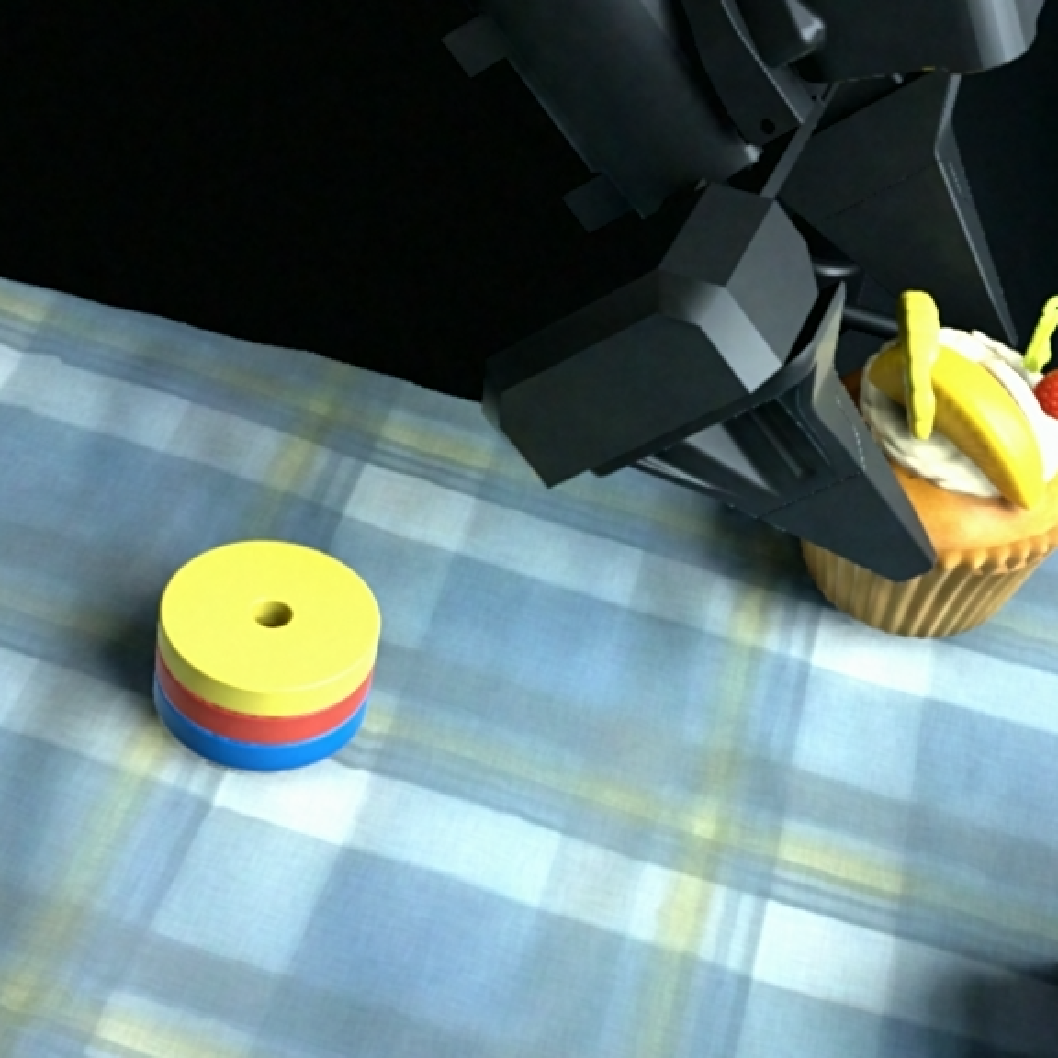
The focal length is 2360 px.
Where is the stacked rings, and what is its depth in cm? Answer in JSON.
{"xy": [296, 664], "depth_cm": 46.1}
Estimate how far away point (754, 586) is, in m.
0.55
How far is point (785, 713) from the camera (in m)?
0.52
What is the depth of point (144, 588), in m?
0.50
